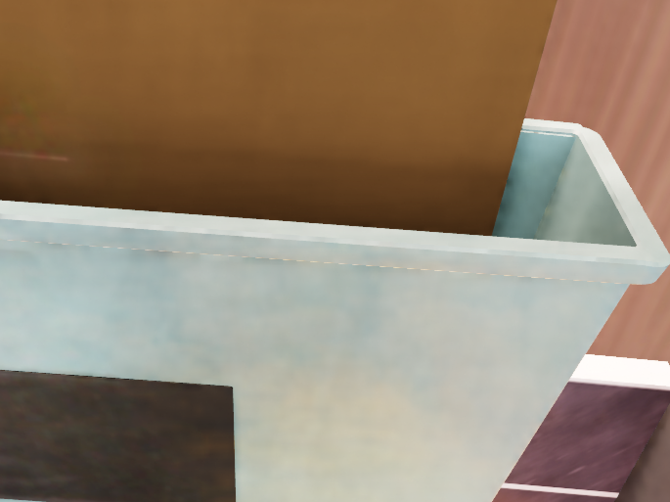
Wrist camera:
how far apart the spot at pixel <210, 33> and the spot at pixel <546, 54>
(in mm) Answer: approximately 190 millimetres
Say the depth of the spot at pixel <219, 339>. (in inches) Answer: approximately 4.7 inches
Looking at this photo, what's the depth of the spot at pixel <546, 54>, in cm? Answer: approximately 27.9 centimetres
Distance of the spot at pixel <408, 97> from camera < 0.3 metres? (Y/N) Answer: Y
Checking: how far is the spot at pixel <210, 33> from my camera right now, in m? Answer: approximately 0.125 metres
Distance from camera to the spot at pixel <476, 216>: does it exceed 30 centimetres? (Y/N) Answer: N
